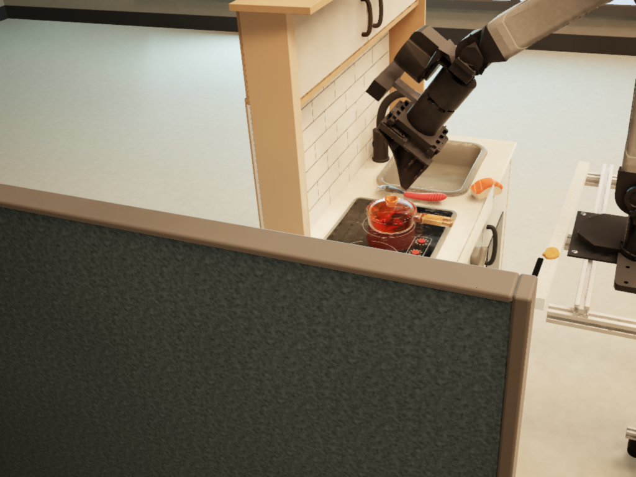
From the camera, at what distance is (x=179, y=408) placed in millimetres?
1046

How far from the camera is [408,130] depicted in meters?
1.10

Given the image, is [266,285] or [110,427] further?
[110,427]

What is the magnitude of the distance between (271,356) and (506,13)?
553mm

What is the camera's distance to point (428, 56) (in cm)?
105.2

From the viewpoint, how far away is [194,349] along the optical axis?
94.8cm

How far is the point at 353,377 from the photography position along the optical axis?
0.85m

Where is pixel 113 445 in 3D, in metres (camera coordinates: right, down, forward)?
(-0.342, 0.345, 1.193)

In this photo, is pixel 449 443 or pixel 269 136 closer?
pixel 449 443

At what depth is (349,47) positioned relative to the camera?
3.695ft

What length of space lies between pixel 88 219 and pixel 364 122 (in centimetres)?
70.4

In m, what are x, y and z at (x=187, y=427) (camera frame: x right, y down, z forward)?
(-0.195, 0.282, 1.067)

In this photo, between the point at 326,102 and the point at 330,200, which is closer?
the point at 326,102

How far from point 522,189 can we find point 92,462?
1994 mm

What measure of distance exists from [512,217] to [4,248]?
1.95 metres

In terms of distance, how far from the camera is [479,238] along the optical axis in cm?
130.2

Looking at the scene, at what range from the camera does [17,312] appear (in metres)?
1.07
